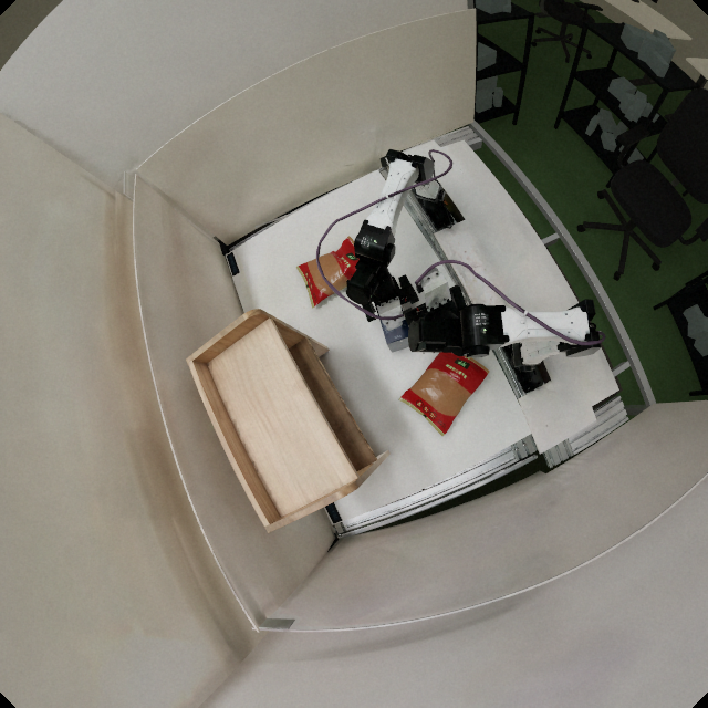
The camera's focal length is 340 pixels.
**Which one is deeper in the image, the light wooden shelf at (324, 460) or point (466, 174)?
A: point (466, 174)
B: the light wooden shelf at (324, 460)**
A

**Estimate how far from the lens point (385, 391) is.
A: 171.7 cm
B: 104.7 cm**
B

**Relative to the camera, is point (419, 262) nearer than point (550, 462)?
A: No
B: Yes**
A

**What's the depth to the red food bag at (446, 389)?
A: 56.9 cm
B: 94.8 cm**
B

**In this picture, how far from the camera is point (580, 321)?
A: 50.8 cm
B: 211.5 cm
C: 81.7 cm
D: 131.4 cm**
A

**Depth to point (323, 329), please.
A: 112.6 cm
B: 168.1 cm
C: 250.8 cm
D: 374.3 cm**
A

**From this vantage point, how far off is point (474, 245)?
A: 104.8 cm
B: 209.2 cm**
A

